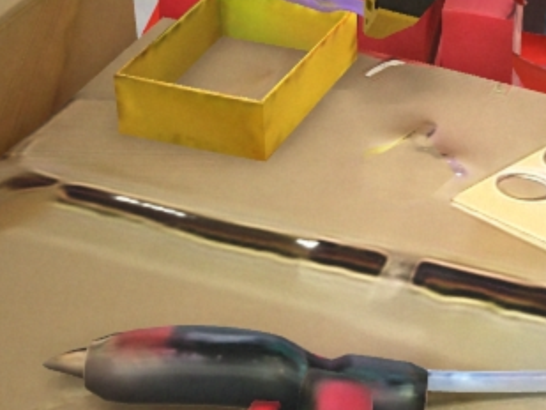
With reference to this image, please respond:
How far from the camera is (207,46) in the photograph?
1256 millimetres

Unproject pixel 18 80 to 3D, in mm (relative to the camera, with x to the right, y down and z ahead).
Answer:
(-186, -92, 1149)

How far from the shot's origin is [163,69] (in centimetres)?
119.0

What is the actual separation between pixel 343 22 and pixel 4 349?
1.328 ft

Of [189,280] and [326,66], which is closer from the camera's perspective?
[189,280]

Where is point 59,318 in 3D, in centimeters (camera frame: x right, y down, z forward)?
(-13.1, 7.0, 95.7)

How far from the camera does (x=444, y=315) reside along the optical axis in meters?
0.936

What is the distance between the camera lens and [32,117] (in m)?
1.176

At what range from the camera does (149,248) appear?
1017mm

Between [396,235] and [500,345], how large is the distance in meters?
0.134

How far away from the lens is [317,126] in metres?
1.143

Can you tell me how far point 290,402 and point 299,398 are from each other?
1.3 cm

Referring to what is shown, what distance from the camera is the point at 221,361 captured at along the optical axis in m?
0.862

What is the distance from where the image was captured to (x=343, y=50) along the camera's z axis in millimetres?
1202

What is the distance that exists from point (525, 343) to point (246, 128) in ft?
0.953

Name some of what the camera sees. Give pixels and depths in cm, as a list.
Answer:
- purple toy (340, 2): 112.6 cm

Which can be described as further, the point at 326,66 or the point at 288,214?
the point at 326,66

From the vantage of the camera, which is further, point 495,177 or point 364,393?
point 495,177
